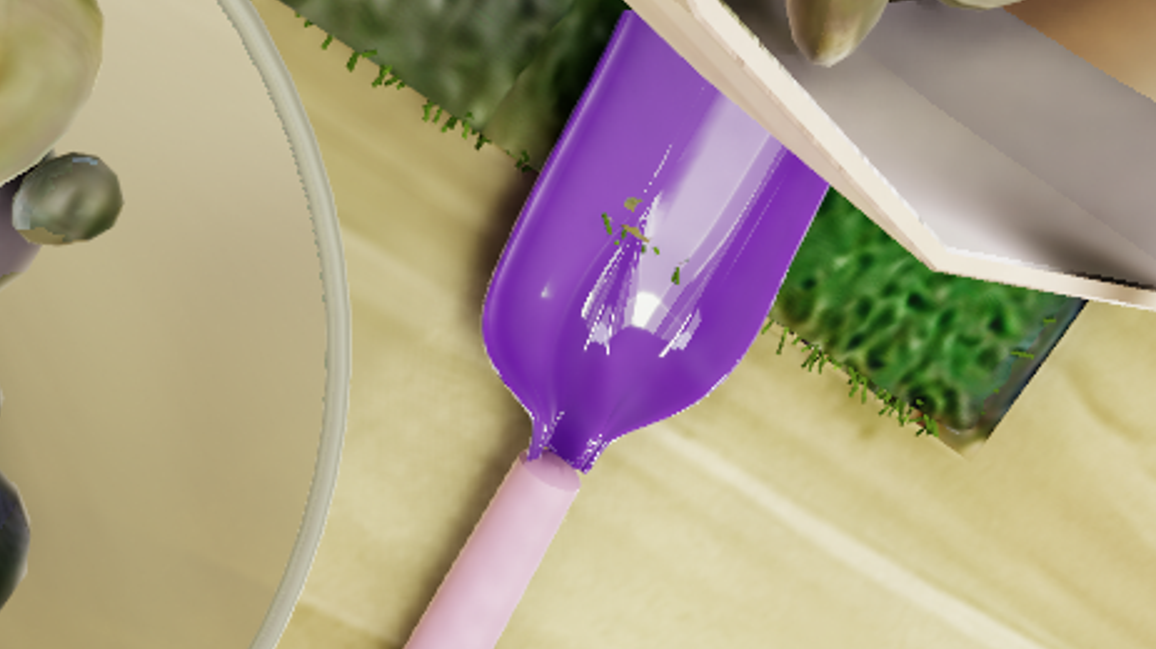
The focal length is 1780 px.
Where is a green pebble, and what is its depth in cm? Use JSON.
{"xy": [48, 198], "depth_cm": 25.1}
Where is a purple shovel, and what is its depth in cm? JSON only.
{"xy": [565, 283], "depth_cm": 39.8}
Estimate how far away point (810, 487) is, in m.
0.47
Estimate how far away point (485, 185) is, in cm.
38.7
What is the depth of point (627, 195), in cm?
39.2
